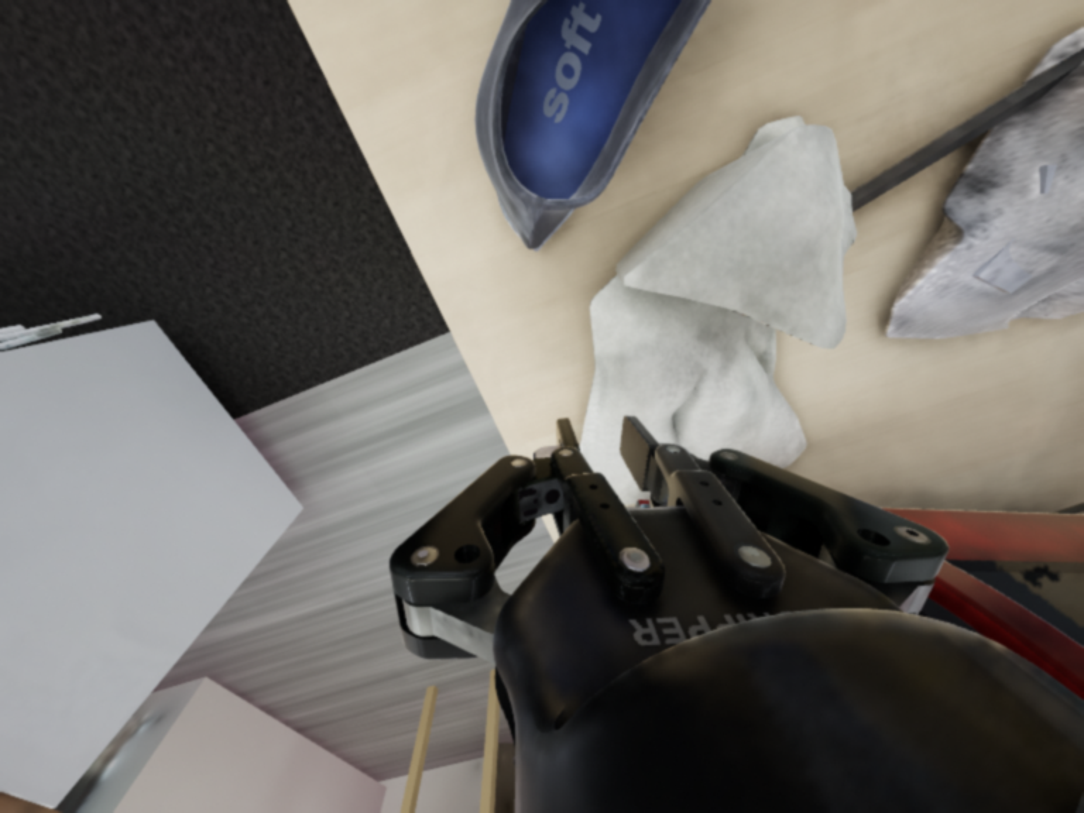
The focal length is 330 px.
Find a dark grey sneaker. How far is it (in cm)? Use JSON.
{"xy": [553, 59], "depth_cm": 14.4}
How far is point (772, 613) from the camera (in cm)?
6.4
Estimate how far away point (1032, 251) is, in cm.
17.3
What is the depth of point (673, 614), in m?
0.064
